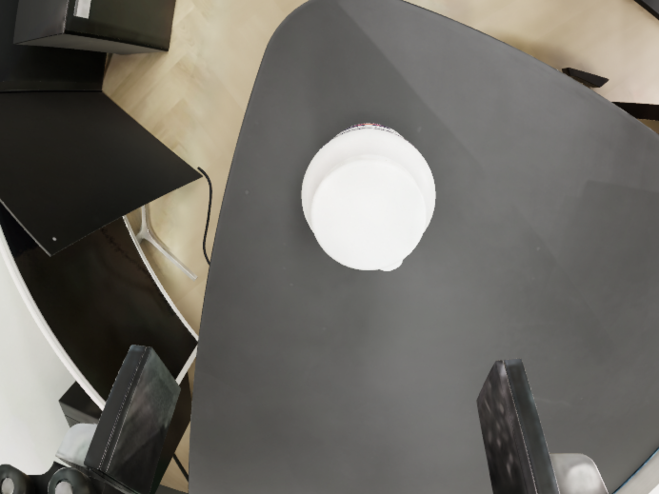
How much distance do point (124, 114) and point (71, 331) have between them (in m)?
0.61

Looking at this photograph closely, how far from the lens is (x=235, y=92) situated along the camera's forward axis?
903 millimetres

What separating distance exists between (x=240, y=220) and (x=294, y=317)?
0.254ft

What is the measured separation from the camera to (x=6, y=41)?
1.647 ft

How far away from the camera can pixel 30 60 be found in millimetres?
600

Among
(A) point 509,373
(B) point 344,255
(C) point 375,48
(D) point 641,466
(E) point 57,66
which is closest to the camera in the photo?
(A) point 509,373

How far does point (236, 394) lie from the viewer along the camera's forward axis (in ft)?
0.97

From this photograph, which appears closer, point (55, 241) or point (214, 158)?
point (55, 241)

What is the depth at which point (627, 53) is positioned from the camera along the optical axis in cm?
72.4

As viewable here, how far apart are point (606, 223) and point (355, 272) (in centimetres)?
18.2

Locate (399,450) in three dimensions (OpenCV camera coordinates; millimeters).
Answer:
(59, 188, 305)

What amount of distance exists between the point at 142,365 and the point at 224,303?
0.595ft

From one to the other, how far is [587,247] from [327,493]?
34.6cm

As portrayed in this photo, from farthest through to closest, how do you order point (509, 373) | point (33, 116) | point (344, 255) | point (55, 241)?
point (33, 116) → point (55, 241) → point (344, 255) → point (509, 373)

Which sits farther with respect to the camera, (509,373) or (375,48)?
(375,48)

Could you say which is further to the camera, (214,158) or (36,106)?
(214,158)

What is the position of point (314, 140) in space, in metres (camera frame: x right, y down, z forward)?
(-0.009, -0.063, 0.215)

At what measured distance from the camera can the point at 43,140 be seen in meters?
0.57

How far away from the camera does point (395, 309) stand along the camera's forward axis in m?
0.25

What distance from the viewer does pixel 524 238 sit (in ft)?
0.73

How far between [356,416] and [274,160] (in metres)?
0.21

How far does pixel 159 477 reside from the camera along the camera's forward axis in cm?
99.8

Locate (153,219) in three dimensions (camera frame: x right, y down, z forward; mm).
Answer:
(-540, -77, 1058)
